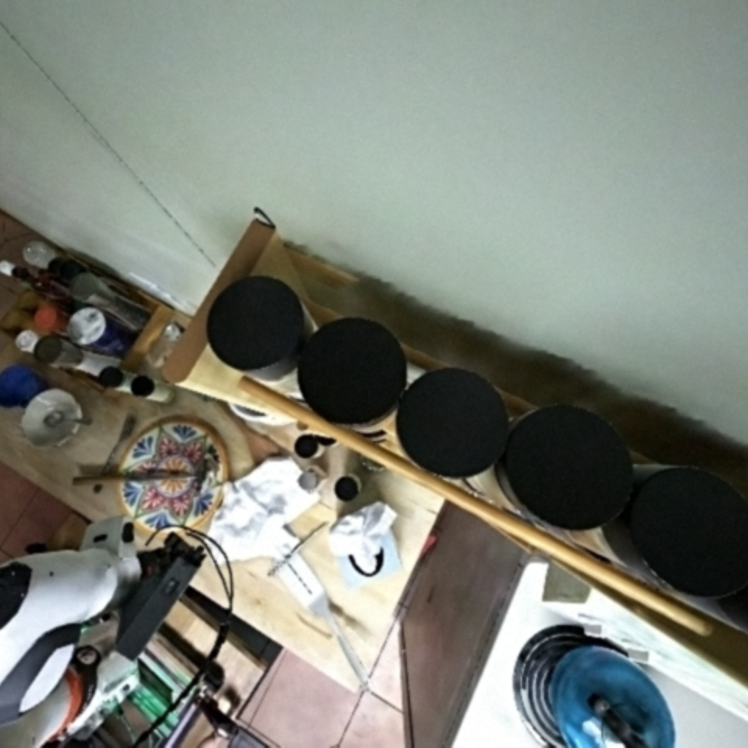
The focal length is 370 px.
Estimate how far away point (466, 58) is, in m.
0.075
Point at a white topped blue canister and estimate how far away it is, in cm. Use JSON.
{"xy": [89, 328], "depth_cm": 81.9}
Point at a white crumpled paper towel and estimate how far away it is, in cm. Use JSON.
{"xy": [265, 518], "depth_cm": 82.1}
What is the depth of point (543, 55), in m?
0.068
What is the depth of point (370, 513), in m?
0.705
